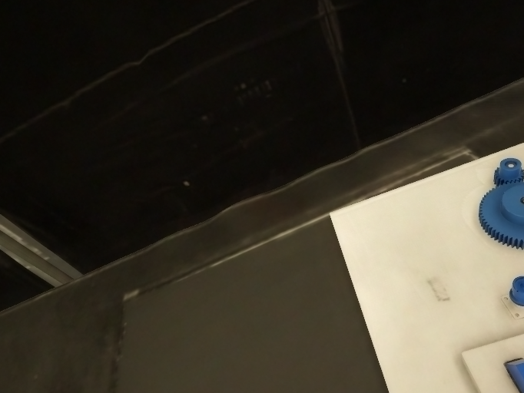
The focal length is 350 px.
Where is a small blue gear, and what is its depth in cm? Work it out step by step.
Location: (516, 175)
Endpoints: (505, 158), (510, 183)
Span in pixels = sqrt((510 - 505)^2 + (183 - 158)^2) = 25 px
Physical span ≈ 2.1 cm
Depth = focal length * physical span / span in pixels = 350 * 2.1 / 25 = 29.4 cm
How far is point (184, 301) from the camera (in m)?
0.340
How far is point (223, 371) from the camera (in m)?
0.278
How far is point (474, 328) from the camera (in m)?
0.232
